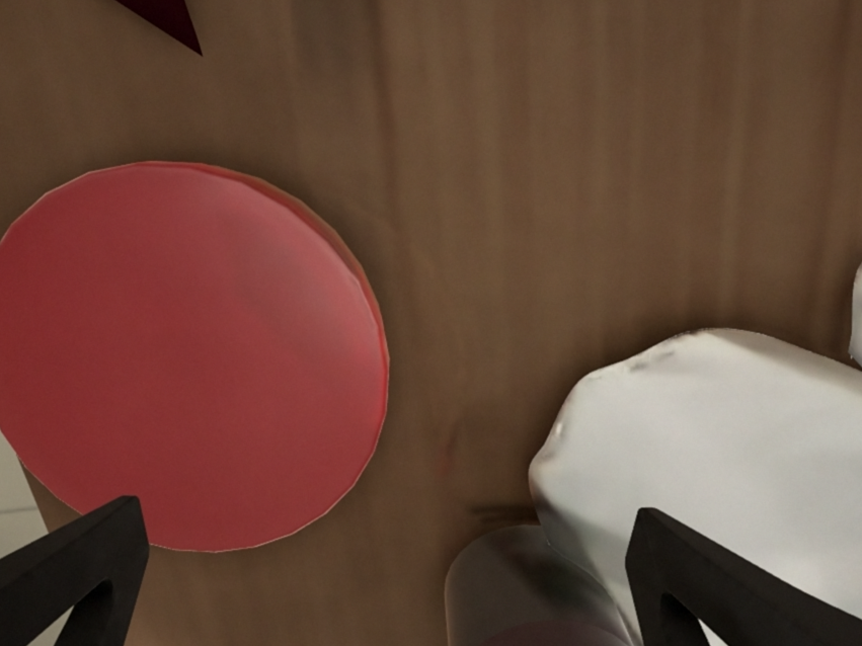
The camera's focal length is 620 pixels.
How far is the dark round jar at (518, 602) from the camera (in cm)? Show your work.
Physical span ≈ 4.9 cm
Edges: (445, 616), (603, 586)
Span in pixels = √((603 − 445)² + (616 − 586)²) = 161 px
Depth = focal length × physical span ÷ span in pixels = 620 × 4.9 ÷ 161 = 18.9 cm
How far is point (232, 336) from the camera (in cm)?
15.8
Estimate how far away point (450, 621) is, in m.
0.194
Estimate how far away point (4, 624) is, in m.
0.074
